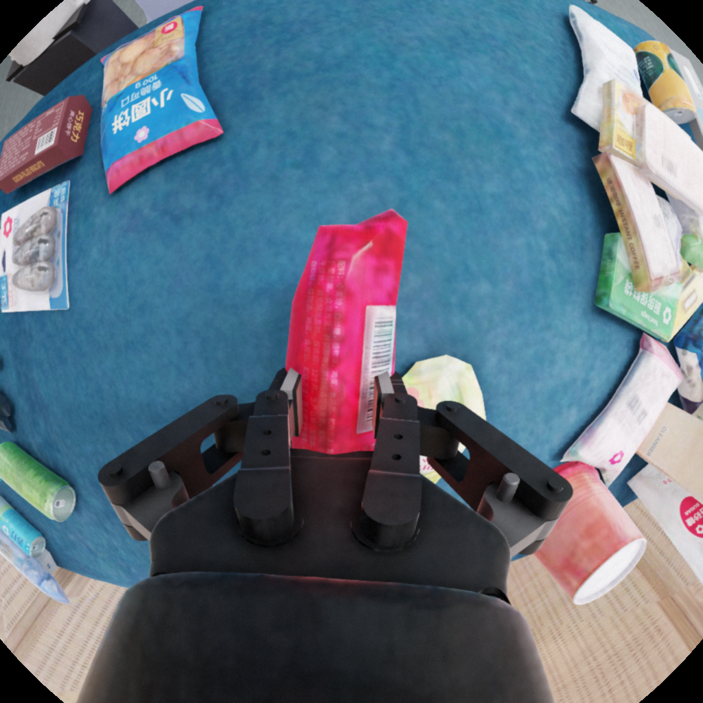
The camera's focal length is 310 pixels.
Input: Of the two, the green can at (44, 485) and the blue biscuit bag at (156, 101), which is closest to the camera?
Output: blue biscuit bag
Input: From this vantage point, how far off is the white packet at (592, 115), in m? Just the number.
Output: 0.160
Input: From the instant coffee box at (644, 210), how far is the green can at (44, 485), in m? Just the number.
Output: 0.683
